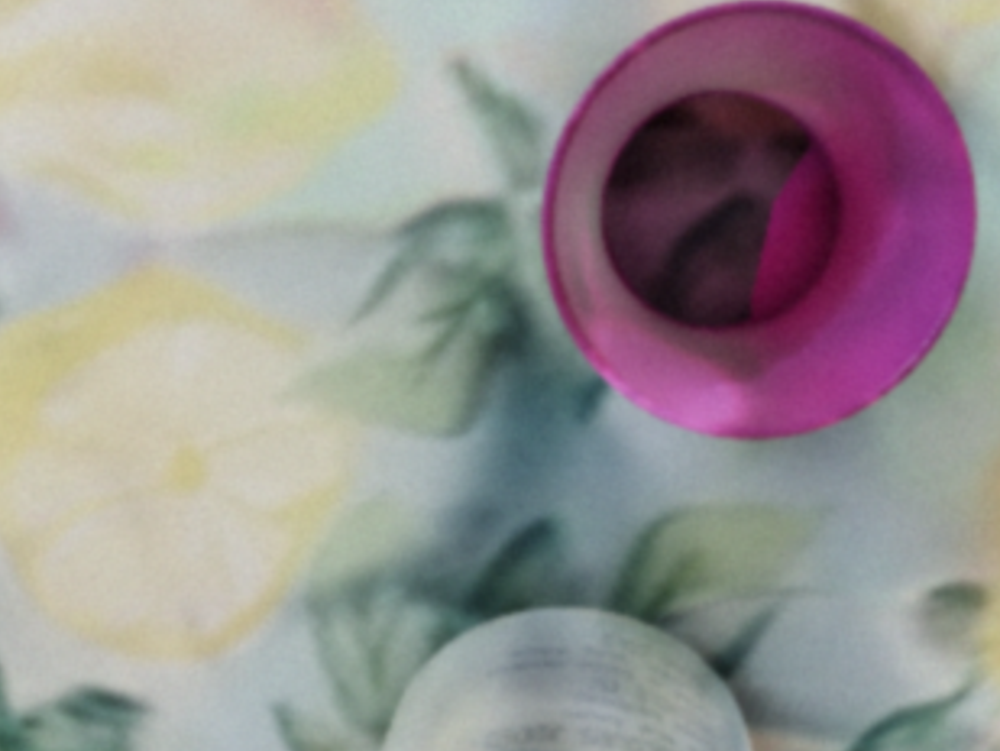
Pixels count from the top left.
Q1. Tell me if the purple cup seen at (x=872, y=160) would slide into a 8 cm opening without touching the sides. Write 1 for yes and 0 for no.
A1. 1

Q2. How far from the camera would you say the purple cup seen at (x=872, y=160) is in centimeters?
A2. 15 cm.

